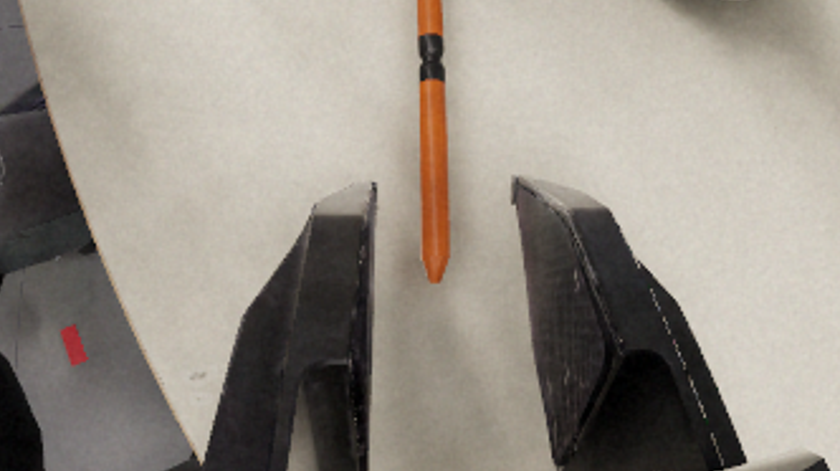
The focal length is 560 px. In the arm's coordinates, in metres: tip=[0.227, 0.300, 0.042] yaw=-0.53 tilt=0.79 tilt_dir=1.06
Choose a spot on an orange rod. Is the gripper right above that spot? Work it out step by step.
Orange rod: at (436, 251)
Where the gripper would land: (437, 215)
Offset right in the picture ≈ -0.001 m
Offset up in the picture ≈ -0.009 m
Picture right, in the arm's axes = (cos(yaw), sin(yaw)) = (cos(-0.53), sin(-0.53)) = (0.863, -0.506)
Picture up, in the arm's axes = (-sin(yaw), cos(yaw)) = (0.506, 0.863)
Move = offset right × picture right + offset up × picture up = -0.001 × (0.863, -0.506) + (-0.009) × (0.506, 0.863) = (-0.005, -0.007) m
Target = tip + move = (0.227, 0.300) + (-0.005, -0.007) = (0.222, 0.293) m
Distance to move = √((-0.005)² + (-0.007)²) = 0.009 m
Lined up (within 0.02 m)? 0.009 < 0.02, so yes
